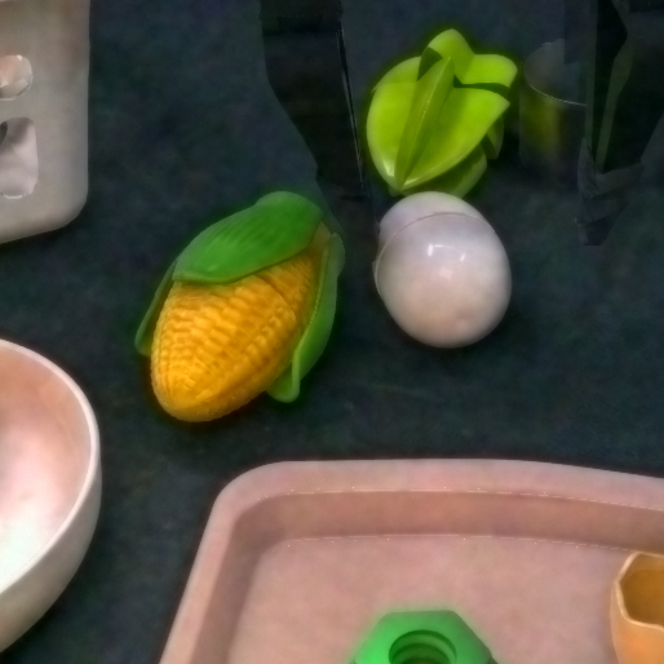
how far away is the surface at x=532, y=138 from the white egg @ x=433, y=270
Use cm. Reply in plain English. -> Straight-line distance, the white egg @ x=433, y=270 to the surface at x=532, y=138: 11.6 centimetres.
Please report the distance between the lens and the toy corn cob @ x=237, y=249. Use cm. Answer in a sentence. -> The camera depth at the toy corn cob @ x=237, y=249 is 41.8 centimetres.
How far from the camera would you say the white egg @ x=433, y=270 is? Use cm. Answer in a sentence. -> Looking through the camera, the white egg @ x=433, y=270 is about 42.4 centimetres away.
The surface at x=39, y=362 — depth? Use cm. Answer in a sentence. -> The distance from the camera to the surface at x=39, y=362 comes out to 40.0 centimetres.
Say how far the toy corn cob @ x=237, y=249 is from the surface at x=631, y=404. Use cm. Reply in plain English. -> Straight-line distance, the toy corn cob @ x=237, y=249 to the surface at x=631, y=404: 11.8 centimetres.
